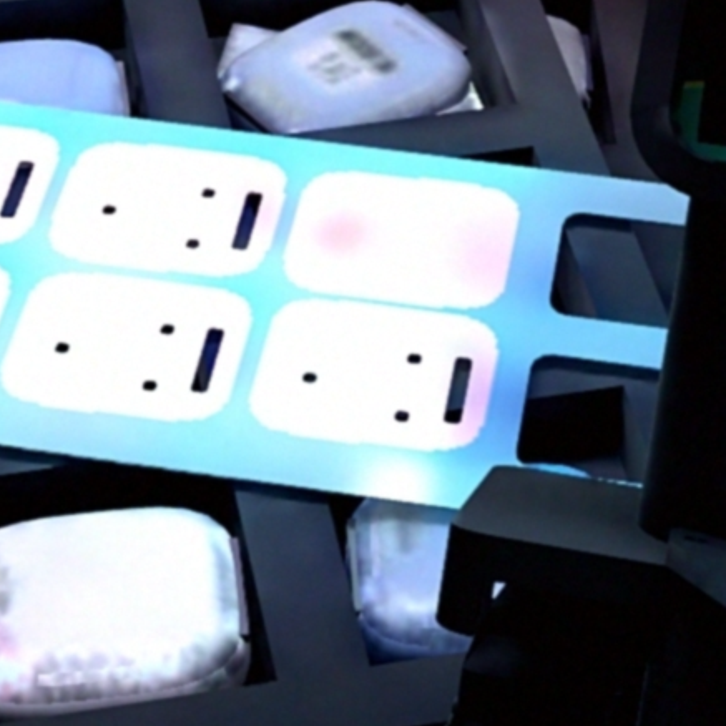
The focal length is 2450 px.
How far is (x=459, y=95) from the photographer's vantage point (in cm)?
54.7

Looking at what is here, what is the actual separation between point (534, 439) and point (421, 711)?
7.8 cm

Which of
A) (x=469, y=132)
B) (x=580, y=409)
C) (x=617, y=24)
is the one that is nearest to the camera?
(x=580, y=409)

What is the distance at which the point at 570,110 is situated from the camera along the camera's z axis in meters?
0.530

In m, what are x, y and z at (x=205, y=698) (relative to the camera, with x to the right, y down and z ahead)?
(-0.027, 0.058, 0.425)

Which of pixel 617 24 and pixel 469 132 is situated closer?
pixel 469 132

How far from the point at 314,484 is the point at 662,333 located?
7.8 cm

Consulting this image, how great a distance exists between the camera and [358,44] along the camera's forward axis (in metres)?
0.549

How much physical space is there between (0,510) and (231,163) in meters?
0.094

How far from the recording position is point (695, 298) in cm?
31.9

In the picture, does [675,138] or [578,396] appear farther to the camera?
[578,396]

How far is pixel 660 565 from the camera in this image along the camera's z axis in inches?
11.92

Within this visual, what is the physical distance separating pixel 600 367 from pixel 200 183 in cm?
9.4

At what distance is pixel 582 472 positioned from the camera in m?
0.467

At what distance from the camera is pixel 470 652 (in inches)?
13.35

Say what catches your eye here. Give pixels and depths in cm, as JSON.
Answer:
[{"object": "flat sheet", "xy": [459, 240], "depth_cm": 49.8}]

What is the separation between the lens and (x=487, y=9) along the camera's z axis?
1.815 ft

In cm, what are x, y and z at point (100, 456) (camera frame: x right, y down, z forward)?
(-4.9, 1.7, 45.9)
